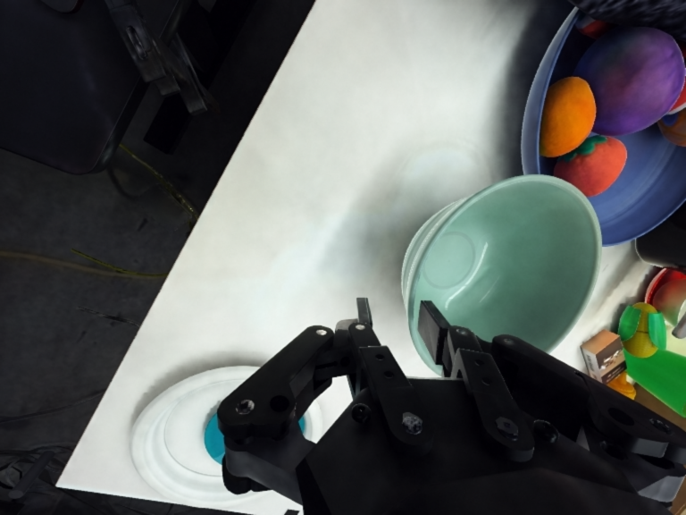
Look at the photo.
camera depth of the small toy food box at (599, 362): 0.367 m.
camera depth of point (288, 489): 0.069 m.
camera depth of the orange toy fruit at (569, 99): 0.205 m.
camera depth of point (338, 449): 0.068 m.
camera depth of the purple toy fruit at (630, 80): 0.197 m.
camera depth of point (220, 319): 0.240 m.
